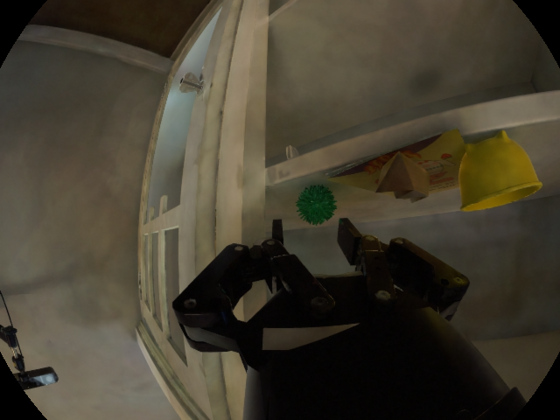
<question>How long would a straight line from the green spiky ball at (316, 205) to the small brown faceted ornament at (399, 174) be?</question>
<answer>83 mm</answer>
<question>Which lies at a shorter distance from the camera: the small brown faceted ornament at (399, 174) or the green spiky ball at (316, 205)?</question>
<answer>The small brown faceted ornament</answer>
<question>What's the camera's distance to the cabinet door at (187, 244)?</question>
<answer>208 mm</answer>
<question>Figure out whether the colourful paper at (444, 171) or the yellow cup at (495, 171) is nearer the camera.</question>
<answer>The yellow cup</answer>
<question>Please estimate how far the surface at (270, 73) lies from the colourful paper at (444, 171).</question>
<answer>379 mm</answer>
